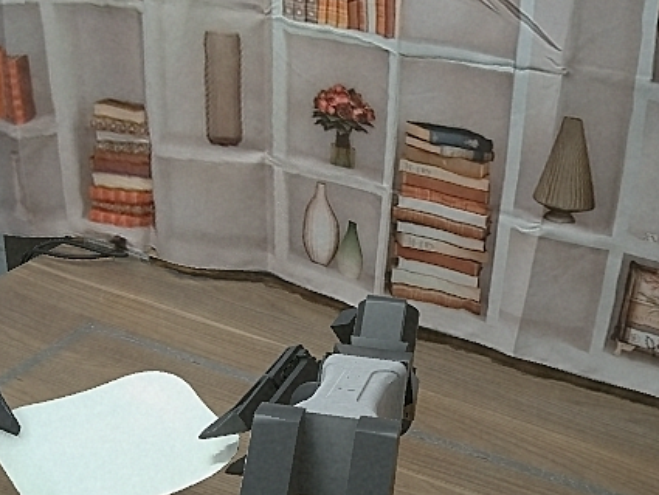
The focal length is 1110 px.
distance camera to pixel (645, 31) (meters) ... 1.3
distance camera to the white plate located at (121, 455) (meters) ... 1.1
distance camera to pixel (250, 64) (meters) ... 1.6
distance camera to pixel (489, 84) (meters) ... 1.4
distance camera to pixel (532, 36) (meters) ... 1.4
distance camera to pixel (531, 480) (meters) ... 1.3
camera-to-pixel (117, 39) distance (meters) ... 1.7
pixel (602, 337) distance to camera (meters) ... 1.5
